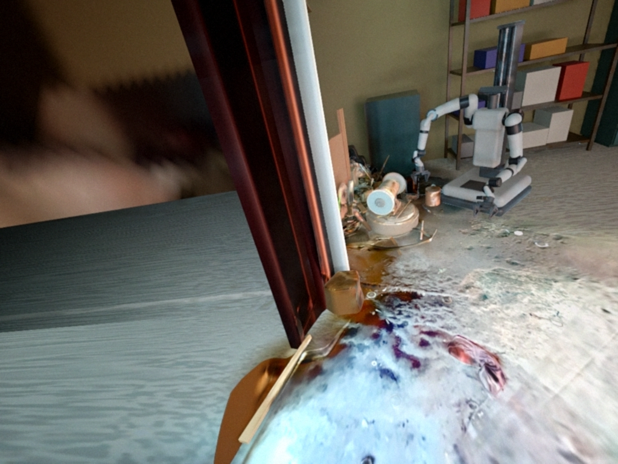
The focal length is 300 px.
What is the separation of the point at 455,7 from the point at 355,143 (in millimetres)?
1487

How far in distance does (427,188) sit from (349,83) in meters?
1.419

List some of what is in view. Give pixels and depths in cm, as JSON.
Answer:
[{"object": "bench grinder", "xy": [393, 183], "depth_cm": 232.0}]

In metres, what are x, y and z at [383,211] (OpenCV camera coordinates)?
(0.564, -0.157, 2.255)

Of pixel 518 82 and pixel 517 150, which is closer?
pixel 517 150

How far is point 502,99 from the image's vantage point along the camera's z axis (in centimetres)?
205.9

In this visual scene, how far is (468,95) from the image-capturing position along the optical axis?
2.104 meters

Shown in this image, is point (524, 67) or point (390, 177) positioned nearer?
point (390, 177)

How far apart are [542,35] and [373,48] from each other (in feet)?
5.096

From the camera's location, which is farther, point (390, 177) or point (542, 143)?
point (542, 143)

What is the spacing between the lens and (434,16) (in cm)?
276.8

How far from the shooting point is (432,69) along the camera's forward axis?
299.1 centimetres

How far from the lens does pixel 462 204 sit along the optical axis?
234.0cm

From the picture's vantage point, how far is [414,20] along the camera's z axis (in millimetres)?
2795

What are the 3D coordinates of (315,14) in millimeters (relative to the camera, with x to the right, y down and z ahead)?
(66, -2063, 2827)

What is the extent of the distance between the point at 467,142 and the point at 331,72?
1.554m

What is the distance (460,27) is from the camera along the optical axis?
9.180 feet

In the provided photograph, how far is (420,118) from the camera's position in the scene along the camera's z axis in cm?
323.9
